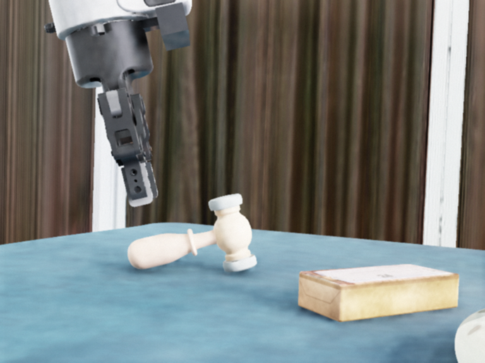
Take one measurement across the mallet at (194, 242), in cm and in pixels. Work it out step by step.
Real size ≈ 12.0 cm
Endpoints: (128, 259), (251, 228)
Size in the image = sqrt((251 - 128)^2 + (259 - 228)^2) = 127 px
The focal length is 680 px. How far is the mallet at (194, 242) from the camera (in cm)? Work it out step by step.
Depth = focal length * real size / size in the image = 680 * 12.0 / 127 = 64.3 cm
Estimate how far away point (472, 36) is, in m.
1.022
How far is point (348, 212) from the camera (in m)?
1.066
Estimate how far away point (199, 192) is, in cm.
111.9
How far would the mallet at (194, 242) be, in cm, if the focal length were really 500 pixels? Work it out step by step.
Depth = focal length * real size / size in the image = 500 * 12.0 / 127 = 47.2 cm
